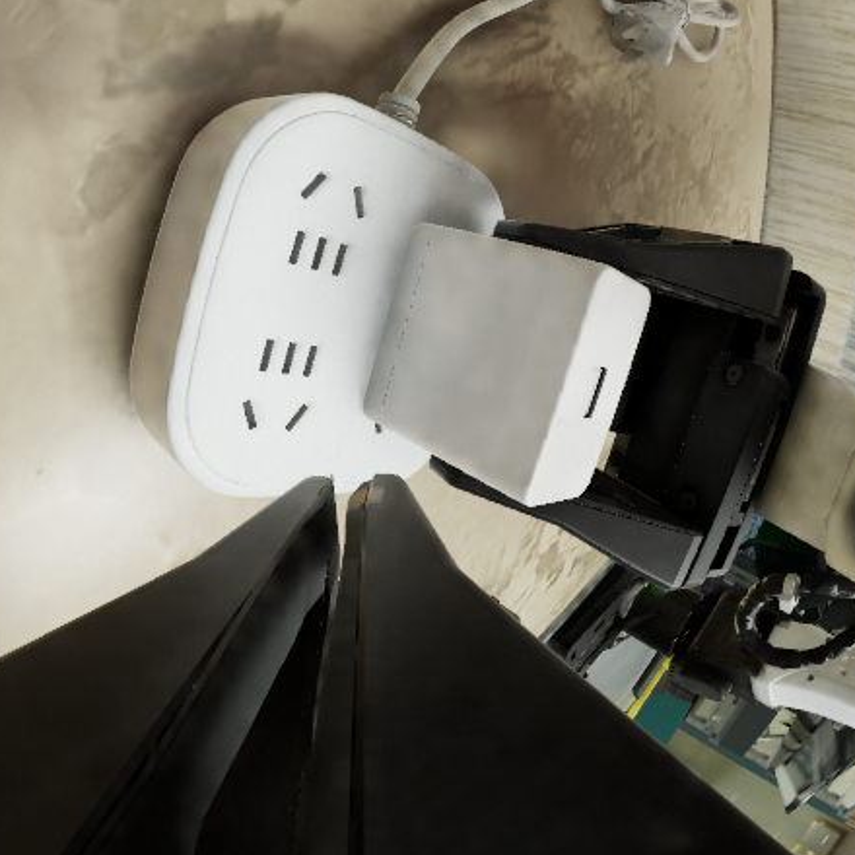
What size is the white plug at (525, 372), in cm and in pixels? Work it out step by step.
Actual size ≈ 6.0 cm
Opposite edges: (383, 330), (617, 400)
Size in pixels = sqrt((617 - 383)^2 + (400 - 330)^2) = 244 px
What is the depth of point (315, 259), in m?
0.133
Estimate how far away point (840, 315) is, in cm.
50.5
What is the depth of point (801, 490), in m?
0.149
